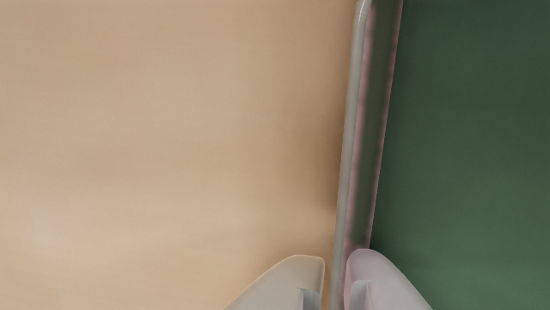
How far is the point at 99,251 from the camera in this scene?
0.118 m

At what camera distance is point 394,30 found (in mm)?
74

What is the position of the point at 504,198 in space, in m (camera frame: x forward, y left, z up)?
(0.086, -0.030, -0.006)

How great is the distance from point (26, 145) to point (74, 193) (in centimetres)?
1.1

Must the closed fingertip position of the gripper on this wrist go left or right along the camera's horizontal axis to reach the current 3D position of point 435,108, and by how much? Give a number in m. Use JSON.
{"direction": "right", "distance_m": 0.026}

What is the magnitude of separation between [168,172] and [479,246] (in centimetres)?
4.8

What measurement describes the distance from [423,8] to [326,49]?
0.052 feet

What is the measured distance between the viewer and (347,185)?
0.062 metres

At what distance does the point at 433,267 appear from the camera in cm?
9.6

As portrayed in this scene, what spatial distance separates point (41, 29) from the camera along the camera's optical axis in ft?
0.301

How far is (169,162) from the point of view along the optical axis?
0.334 ft

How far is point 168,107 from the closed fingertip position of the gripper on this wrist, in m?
0.023

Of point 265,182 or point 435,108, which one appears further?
point 265,182

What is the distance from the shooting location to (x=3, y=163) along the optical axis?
11.0cm

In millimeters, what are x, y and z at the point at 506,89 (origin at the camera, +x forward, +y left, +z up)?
(76, -27, 8)

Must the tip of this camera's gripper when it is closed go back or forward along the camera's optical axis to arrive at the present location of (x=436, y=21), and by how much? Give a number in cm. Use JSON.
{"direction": "back", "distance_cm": 2.2}

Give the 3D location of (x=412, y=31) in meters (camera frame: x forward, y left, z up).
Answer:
(0.074, -0.016, 0.014)

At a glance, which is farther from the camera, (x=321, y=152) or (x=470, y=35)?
(x=321, y=152)

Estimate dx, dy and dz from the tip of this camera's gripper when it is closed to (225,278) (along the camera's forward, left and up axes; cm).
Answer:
(2.1, 0.3, -0.8)

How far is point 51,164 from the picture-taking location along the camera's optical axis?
0.107m

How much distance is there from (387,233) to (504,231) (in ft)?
0.053

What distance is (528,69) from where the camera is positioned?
0.244 feet

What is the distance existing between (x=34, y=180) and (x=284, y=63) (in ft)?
0.168
